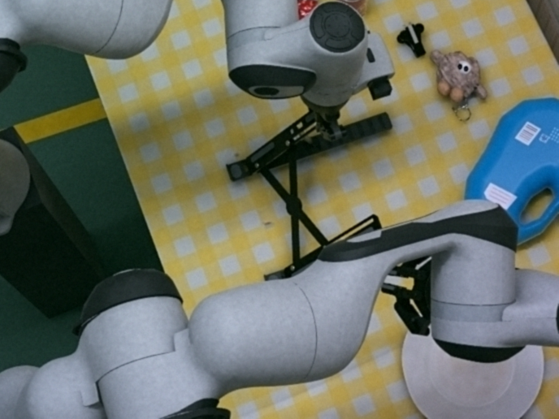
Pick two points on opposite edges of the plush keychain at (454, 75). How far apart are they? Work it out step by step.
Physical size ≈ 7.0 cm
Edges: (436, 79), (480, 70)
Size in the image = √((480 - 436)² + (79 - 70)²) = 45 px
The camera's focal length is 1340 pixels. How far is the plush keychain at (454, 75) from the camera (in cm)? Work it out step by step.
Distance = focal length · physical size / size in the image = 1340 · 7.0 / 45 = 208.4 cm
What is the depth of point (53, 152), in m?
2.90
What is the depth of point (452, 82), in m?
2.10
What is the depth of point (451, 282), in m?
1.52
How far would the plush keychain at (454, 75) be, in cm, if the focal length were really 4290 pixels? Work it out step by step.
Distance = focal length · physical size / size in the image = 4290 · 7.0 / 45 = 667.3 cm
